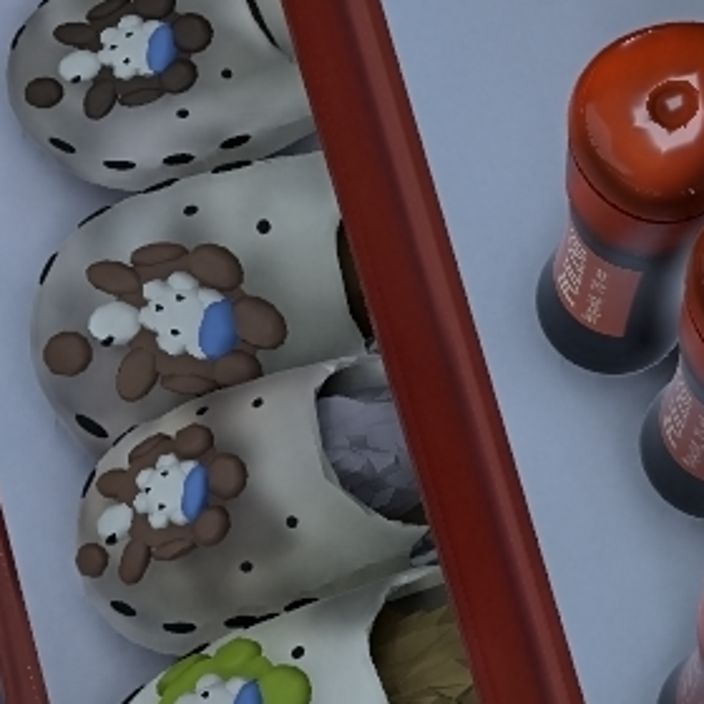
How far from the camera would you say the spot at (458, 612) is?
39.5 in.
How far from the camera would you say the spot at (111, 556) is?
51.0 in.
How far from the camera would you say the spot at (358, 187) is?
40.7 in.
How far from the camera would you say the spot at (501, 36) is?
40.3 in.
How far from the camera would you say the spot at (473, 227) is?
39.6 in.
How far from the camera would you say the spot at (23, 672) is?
52.6 in.
